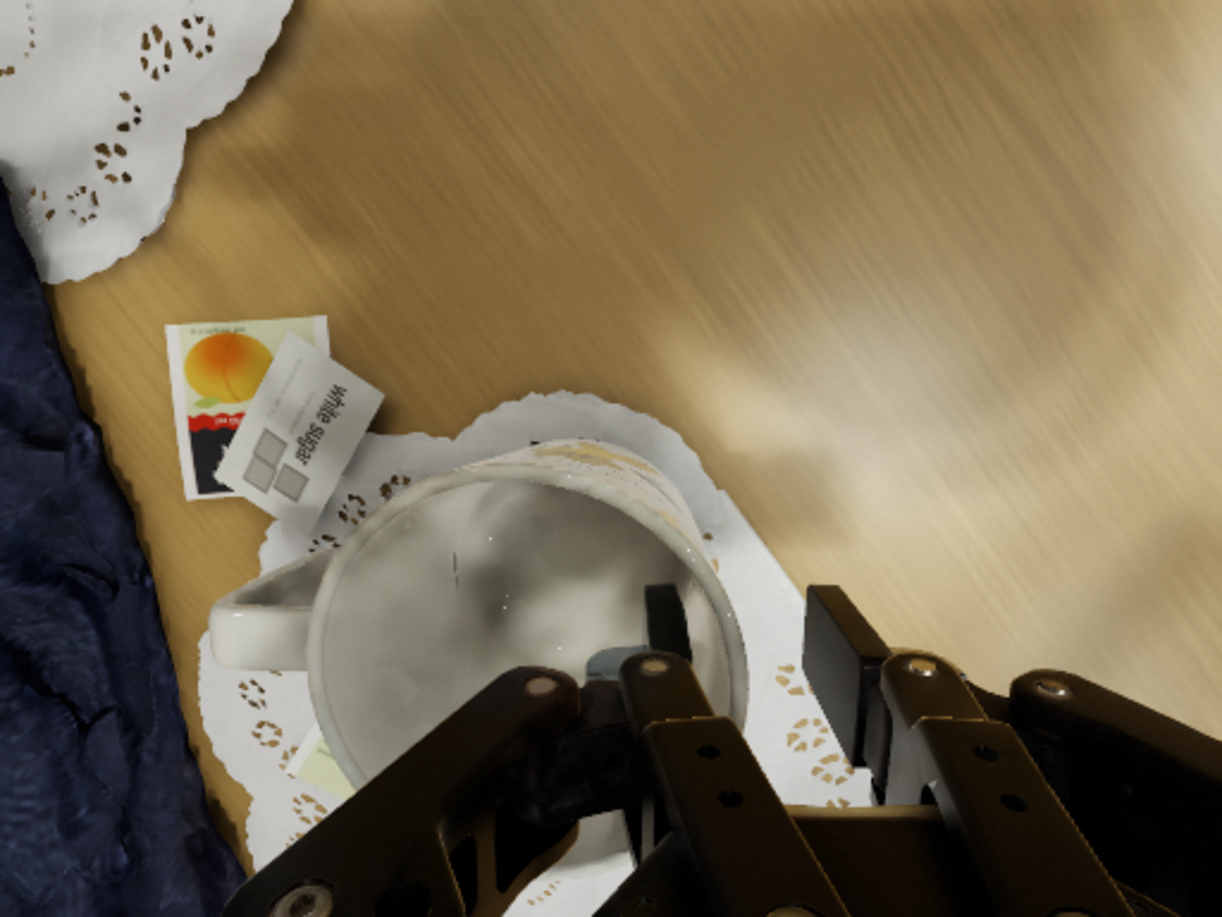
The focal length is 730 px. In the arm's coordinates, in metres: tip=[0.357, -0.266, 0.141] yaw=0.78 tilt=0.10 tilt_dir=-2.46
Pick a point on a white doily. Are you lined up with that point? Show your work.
White doily: at (232, 68)
Going straight down, the gripper lands at: (724, 535)
Error right in the image ≈ -0.149 m
Error up in the image ≈ 0.139 m
Image right, in the arm's axes = (cos(yaw), sin(yaw)) = (cos(0.78), sin(0.78)) = (0.711, 0.703)
Image up, in the arm's axes = (-sin(yaw), cos(yaw)) = (-0.703, 0.711)
Move = error right × image right + error up × image up = -0.149 × (0.711, 0.703) + 0.139 × (-0.703, 0.711) = (-0.204, -0.006) m
Target = tip + move = (0.357, -0.266) + (-0.204, -0.006) = (0.153, -0.272) m
Distance to move = √((-0.204)² + (-0.006)²) = 0.204 m
Lined up (within 0.02 m)? 0.204 ≥ 0.02, so no
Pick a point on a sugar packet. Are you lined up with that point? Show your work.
Sugar packet: at (306, 421)
Going straight down, the gripper lands at: (724, 535)
Error right in the image ≈ -0.134 m
Error up in the image ≈ 0.034 m
Image right, in the arm's axes = (cos(yaw), sin(yaw)) = (cos(0.78), sin(0.78)) = (0.711, 0.703)
Image up, in the arm's axes = (-sin(yaw), cos(yaw)) = (-0.703, 0.711)
Move = error right × image right + error up × image up = -0.134 × (0.711, 0.703) + 0.034 × (-0.703, 0.711) = (-0.119, -0.070) m
Target = tip + move = (0.357, -0.266) + (-0.119, -0.070) = (0.238, -0.336) m
Distance to move = √((-0.119)² + (-0.070)²) = 0.138 m
Lined up (within 0.02 m)? 0.138 ≥ 0.02, so no
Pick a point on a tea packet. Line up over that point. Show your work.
Tea packet: at (206, 361)
Going straight down, the gripper lands at: (724, 535)
Error right in the image ≈ -0.169 m
Error up in the image ≈ 0.052 m
Image right, in the arm's axes = (cos(yaw), sin(yaw)) = (cos(0.78), sin(0.78)) = (0.711, 0.703)
Image up, in the arm's axes = (-sin(yaw), cos(yaw)) = (-0.703, 0.711)
Move = error right × image right + error up × image up = -0.169 × (0.711, 0.703) + 0.052 × (-0.703, 0.711) = (-0.157, -0.082) m
Target = tip + move = (0.357, -0.266) + (-0.157, -0.082) = (0.200, -0.348) m
Distance to move = √((-0.157)² + (-0.082)²) = 0.177 m
Already lined up (within 0.02 m)? 0.177 ≥ 0.02, so no
